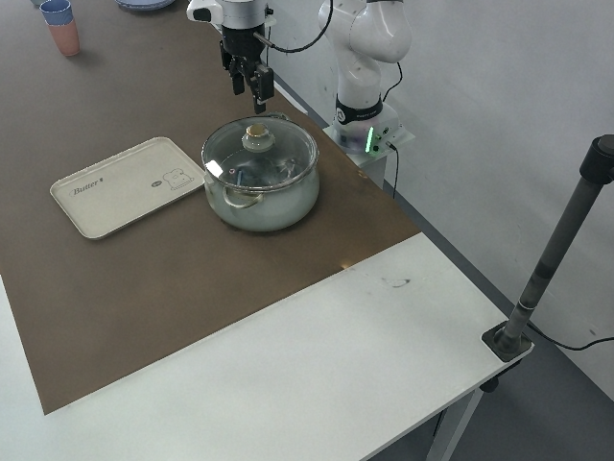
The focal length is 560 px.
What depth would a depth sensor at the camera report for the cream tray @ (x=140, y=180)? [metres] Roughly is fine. 1.3 meters.
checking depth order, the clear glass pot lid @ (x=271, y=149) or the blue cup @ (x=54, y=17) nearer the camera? The clear glass pot lid.
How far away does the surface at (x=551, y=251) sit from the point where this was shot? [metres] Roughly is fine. 0.8 meters.
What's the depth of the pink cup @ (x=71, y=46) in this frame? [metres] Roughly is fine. 1.7 meters.
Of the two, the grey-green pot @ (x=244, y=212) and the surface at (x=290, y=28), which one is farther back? The surface at (x=290, y=28).
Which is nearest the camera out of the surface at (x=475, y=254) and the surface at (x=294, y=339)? The surface at (x=294, y=339).
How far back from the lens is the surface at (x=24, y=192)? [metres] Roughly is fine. 1.3 meters.
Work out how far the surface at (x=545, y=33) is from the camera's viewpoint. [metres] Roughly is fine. 1.5 meters.
